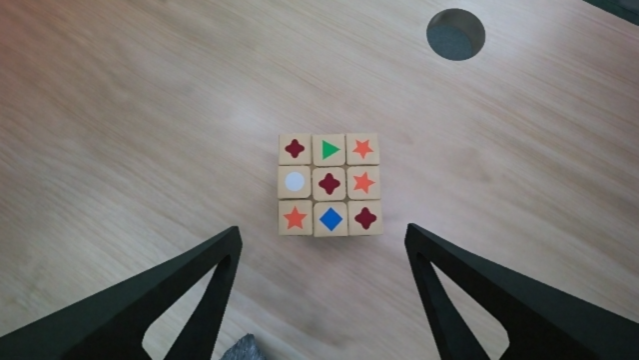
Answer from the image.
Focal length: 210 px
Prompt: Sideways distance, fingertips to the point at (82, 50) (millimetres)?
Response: 221mm left.

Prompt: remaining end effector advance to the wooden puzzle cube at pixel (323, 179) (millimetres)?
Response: Around 15mm.

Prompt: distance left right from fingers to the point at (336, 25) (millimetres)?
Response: 13mm right.

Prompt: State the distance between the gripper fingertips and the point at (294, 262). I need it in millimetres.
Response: Around 67mm.

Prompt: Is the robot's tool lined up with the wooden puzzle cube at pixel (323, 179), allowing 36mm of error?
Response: Yep.

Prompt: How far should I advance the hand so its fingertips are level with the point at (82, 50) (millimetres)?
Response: Around 140mm.

